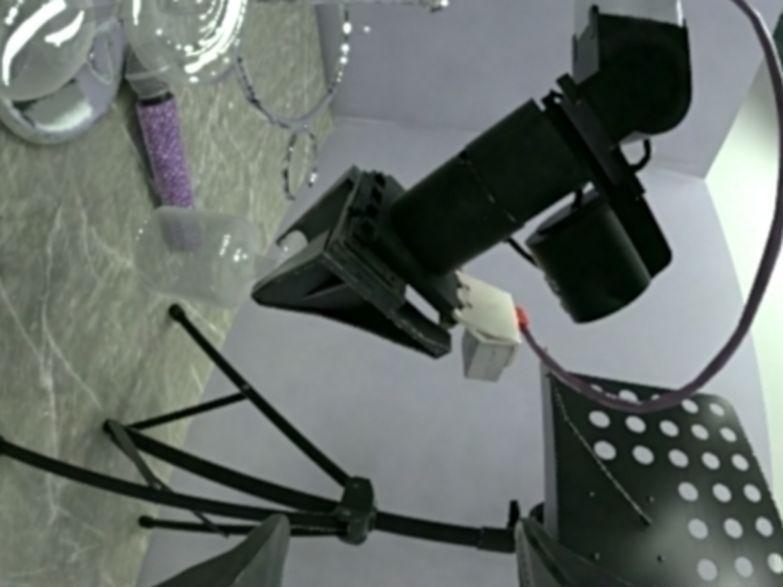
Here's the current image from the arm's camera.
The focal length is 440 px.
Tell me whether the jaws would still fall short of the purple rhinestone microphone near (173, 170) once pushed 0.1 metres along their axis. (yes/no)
yes

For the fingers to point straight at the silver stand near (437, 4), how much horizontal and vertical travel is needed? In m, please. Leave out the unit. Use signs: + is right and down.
[0.018, -0.249]

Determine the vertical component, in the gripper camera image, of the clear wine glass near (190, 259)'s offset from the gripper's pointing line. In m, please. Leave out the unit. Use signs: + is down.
-0.125

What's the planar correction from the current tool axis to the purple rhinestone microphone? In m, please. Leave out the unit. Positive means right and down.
[-0.238, -0.233]

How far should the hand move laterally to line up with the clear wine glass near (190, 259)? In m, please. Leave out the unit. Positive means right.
-0.139

